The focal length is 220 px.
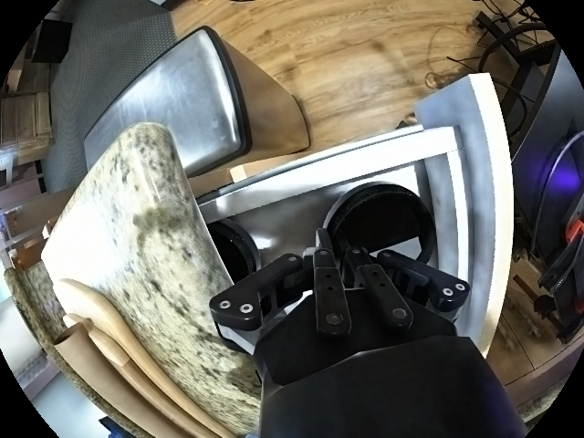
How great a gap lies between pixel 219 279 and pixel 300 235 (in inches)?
4.33

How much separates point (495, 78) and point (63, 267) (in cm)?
87.0

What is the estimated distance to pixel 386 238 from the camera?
7.05 inches

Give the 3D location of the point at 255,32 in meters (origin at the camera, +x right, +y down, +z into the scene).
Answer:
(-0.166, -0.858, 0.747)

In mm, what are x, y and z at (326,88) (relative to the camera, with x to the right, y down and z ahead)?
(140, -533, 786)

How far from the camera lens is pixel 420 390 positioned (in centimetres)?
2.6

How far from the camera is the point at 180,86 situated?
273 millimetres

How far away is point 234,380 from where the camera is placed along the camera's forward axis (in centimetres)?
13.7

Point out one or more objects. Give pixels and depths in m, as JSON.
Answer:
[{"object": "wooden cutting board", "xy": [71, 292], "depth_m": 0.164}, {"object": "brown cardboard tube", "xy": [106, 373], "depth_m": 0.144}]

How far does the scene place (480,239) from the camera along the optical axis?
0.400 ft

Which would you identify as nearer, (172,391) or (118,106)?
(172,391)

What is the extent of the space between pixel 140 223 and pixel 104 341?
0.17 meters

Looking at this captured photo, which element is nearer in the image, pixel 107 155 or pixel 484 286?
pixel 107 155

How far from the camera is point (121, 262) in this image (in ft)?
0.40

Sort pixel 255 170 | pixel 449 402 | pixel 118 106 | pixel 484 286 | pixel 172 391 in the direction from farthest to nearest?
pixel 118 106 > pixel 255 170 > pixel 172 391 > pixel 484 286 > pixel 449 402

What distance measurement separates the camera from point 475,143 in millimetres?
99

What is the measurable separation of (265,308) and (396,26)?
1.10 metres

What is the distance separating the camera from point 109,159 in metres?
0.10
